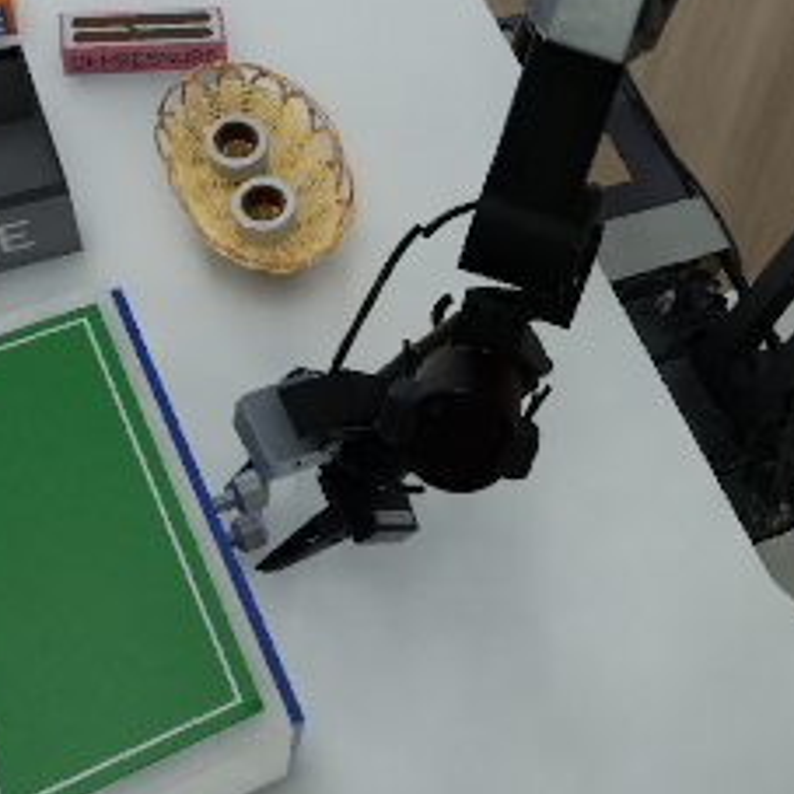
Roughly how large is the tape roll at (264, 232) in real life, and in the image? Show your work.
Physical span ≈ 4.6 cm
Edge pixels: (230, 211), (297, 211)
Span in the image = 297 - 230 = 67 px
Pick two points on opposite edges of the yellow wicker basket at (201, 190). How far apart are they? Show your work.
Physical span ≈ 12.1 cm
Edge pixels: (180, 202), (333, 126)
Span in the image = √((333 - 180)² + (202 - 126)²) = 171 px
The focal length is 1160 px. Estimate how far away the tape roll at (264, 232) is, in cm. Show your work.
Depth = focal length × physical span / span in the image = 1160 × 4.6 / 67 = 79.6 cm
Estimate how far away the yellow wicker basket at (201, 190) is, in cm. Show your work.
Depth = focal length × physical span / span in the image = 1160 × 12.1 / 171 = 82.1 cm
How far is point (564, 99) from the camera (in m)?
0.567
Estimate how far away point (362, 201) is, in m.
0.872
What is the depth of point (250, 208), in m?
0.827
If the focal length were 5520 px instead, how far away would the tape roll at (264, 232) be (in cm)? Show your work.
Depth = focal length × physical span / span in the image = 5520 × 4.6 / 67 = 379.0 cm
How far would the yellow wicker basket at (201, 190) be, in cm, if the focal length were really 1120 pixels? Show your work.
Depth = focal length × physical span / span in the image = 1120 × 12.1 / 171 = 79.3 cm
